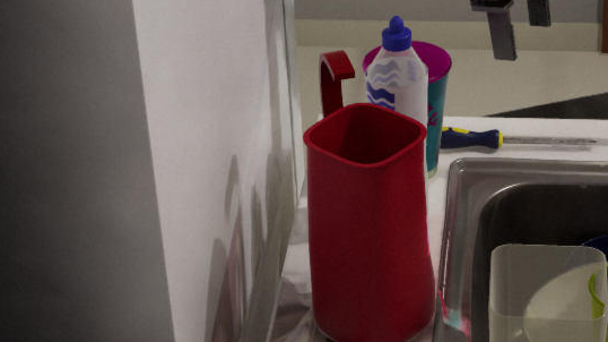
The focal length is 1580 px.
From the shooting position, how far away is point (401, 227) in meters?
1.429

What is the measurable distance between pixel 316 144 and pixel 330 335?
19.2 cm

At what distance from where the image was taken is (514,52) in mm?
1666

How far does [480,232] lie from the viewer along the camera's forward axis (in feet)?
5.565

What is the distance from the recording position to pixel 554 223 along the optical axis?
69.18 inches

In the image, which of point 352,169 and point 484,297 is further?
point 484,297

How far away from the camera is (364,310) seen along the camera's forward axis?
1455 millimetres

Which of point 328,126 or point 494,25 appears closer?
point 328,126

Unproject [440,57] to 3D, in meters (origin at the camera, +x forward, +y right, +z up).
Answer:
(1.710, 0.147, 0.123)

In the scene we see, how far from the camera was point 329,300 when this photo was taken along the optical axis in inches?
58.33

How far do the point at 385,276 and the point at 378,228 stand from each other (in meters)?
0.055

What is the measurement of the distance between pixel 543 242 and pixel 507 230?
47mm

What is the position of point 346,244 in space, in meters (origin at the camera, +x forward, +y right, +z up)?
(1.428, 0.038, -0.066)

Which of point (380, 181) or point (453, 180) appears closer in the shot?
point (380, 181)

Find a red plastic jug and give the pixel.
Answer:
(350, 225)

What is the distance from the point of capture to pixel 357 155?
4.896ft

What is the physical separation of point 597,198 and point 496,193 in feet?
0.370

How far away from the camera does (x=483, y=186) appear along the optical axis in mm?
1735
